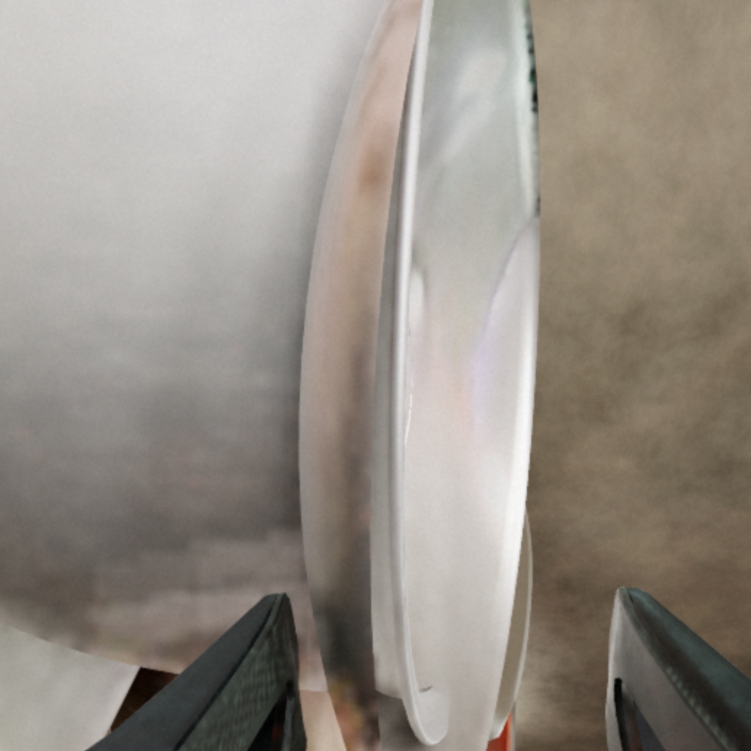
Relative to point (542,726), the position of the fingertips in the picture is higher.
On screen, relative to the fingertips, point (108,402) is higher.
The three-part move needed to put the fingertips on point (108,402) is 2.3 inches left, 0.8 inches up and 1.3 inches forward.
